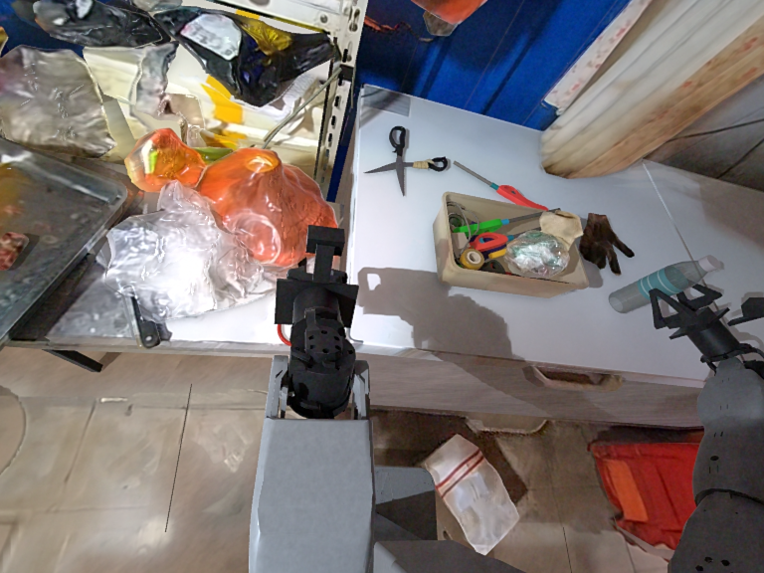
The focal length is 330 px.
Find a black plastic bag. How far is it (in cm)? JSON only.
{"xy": [223, 46], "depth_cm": 57.4}
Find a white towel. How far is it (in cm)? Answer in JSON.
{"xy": [481, 494], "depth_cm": 114.2}
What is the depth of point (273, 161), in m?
0.558
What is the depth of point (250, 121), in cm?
66.0
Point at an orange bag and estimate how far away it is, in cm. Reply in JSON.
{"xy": [246, 204], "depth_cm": 59.1}
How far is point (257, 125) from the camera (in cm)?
66.9
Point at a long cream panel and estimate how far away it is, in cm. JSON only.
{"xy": [671, 46], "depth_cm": 65.7}
